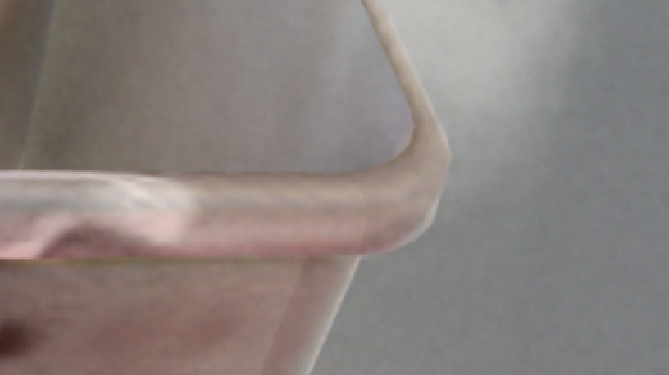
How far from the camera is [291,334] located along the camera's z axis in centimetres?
39.7

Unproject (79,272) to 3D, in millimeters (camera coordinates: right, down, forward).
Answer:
(-32, 11, 376)

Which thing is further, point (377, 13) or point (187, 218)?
point (377, 13)

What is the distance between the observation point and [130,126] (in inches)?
19.28

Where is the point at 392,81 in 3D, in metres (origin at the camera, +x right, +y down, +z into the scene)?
(0.008, -0.014, 0.396)

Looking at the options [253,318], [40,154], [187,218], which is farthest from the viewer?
[40,154]

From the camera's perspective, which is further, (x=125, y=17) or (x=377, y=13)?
(x=125, y=17)

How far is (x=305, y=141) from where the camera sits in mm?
422

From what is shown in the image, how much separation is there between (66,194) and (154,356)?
39 mm

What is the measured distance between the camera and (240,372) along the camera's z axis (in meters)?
0.40

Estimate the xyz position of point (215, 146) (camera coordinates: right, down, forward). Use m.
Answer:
(-0.018, -0.006, 0.454)

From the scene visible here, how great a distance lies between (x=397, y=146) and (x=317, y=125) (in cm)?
2.8

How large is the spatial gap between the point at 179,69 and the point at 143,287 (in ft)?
0.31

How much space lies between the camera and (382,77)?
1.309ft

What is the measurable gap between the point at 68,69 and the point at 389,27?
0.13 metres

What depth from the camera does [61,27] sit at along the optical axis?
20.73 inches

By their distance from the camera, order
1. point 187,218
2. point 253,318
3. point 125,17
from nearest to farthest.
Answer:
point 187,218 → point 253,318 → point 125,17

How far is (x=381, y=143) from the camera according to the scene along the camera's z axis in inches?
15.67

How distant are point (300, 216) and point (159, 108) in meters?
0.11

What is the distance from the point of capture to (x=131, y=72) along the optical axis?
491mm

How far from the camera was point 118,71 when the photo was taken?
1.630 feet
